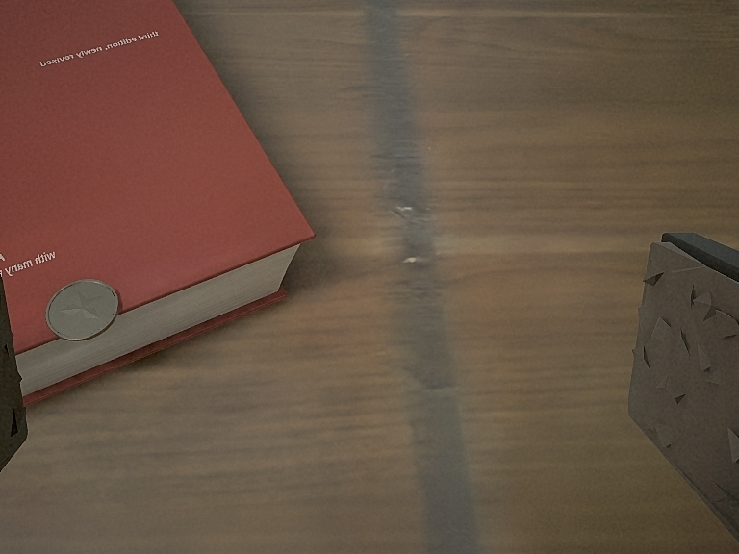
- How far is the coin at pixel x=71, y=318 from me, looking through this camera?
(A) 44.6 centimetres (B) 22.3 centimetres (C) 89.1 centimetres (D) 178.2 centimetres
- B
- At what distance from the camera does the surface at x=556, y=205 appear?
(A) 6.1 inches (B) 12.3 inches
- B
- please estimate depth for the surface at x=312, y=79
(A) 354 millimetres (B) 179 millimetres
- A
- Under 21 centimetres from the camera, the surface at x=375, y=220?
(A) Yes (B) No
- B
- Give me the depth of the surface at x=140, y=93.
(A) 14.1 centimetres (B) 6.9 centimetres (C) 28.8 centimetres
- C
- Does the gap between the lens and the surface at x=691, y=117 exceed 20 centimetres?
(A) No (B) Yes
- B
